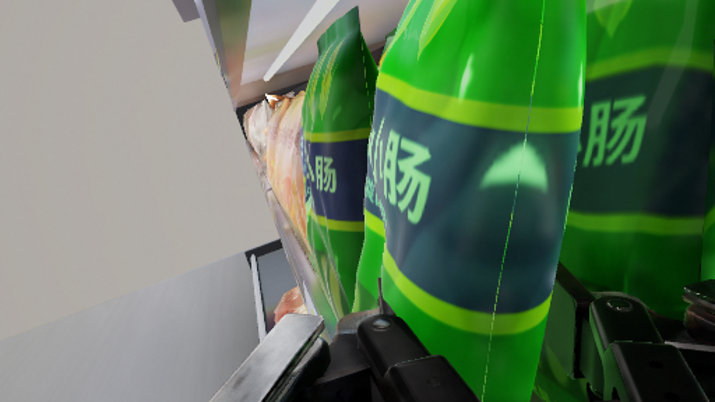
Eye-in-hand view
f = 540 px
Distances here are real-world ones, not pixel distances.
Operator: What's the distance between the spot at pixel 374,120 and the spot at pixel 563,344?
Robot: 7.7 centimeters or so.
Operator: Could you estimate how far the spot at pixel 506,371 is from the camera?
Robot: Around 11.3 centimeters.
Operator: Give me the range from the camera to the spot at pixel 539,13.
Robot: 8.9 centimeters from the camera.
Operator: Tell me the distance from the camera to the spot at pixel 578,331.
Robot: About 13.1 centimeters from the camera.
Operator: Am I right that the spot at pixel 563,344 is closer to the camera than the spot at pixel 340,374, or not? Return a boolean.
Robot: False
